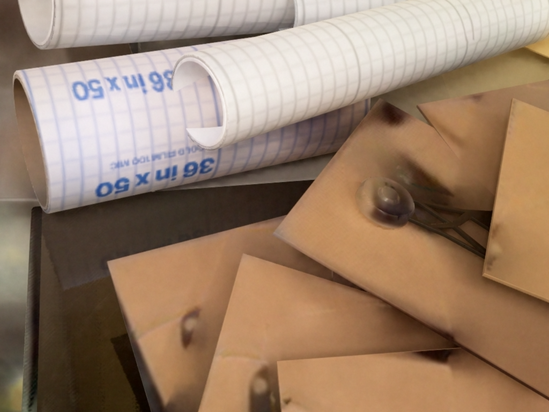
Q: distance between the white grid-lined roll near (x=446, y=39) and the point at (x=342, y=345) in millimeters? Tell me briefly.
Somewhere around 223 millimetres.
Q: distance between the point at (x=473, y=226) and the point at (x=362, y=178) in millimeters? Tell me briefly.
Somewhere around 67 millimetres.
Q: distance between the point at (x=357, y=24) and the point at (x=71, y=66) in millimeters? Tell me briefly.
Somewhere around 169 millimetres.
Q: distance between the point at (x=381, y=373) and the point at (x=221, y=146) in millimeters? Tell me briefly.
Somewhere around 147 millimetres.
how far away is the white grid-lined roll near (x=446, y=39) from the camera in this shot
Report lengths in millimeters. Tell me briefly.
About 507 millimetres from the camera.
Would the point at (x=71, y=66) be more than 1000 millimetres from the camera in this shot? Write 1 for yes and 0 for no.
0
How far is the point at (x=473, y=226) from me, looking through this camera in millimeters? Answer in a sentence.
The point at (x=473, y=226) sits about 434 millimetres away.
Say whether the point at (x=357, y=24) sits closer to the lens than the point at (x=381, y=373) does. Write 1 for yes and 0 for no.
0
